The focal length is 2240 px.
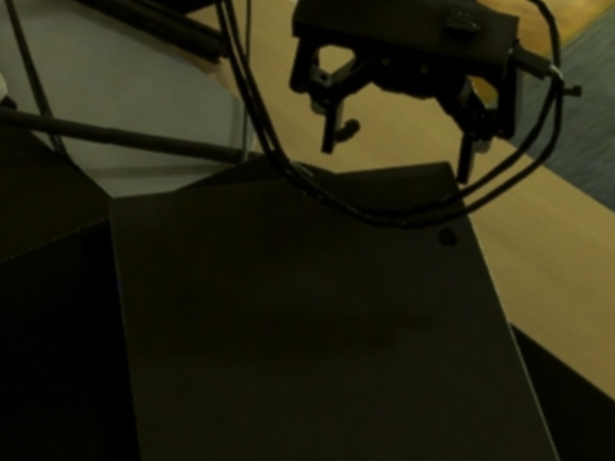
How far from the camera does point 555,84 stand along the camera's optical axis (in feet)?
4.375

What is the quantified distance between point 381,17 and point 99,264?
0.261 metres

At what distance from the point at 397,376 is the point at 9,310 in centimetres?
26.3

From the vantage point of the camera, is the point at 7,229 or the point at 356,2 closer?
the point at 356,2

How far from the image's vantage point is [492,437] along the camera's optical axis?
1257mm

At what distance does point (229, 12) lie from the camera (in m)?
1.305

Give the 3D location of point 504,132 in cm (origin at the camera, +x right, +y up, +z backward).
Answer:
(12.7, 6.3, -144.1)

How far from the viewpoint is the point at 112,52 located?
1.831m

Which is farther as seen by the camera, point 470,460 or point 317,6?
point 317,6

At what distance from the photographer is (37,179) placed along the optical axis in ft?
5.443

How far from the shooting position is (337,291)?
137.4 cm

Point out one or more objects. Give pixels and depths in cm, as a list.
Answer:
- black rectangular slab (274, 321): 135.1 cm

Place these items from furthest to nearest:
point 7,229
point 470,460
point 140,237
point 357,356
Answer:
point 7,229
point 140,237
point 357,356
point 470,460

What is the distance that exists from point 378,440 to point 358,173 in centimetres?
27.2

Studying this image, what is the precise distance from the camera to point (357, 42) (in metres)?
1.327

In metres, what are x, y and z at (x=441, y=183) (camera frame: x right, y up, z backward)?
(0.088, 0.031, -1.468)

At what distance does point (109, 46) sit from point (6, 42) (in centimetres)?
8.7

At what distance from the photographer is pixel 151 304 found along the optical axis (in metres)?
1.370
